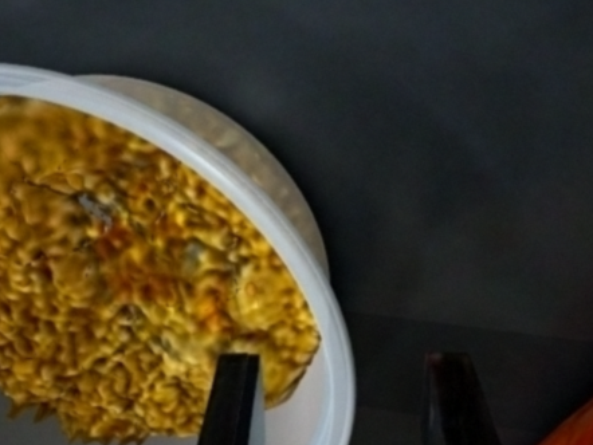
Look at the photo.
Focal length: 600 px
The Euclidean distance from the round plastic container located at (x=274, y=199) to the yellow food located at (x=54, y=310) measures 7.0 centimetres.
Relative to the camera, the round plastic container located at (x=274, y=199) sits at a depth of 11.5 centimetres.
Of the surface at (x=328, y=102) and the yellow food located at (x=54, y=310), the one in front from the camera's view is the surface at (x=328, y=102).
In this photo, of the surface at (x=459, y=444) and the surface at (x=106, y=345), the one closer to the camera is the surface at (x=459, y=444).
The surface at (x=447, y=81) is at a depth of 12.0 centimetres.
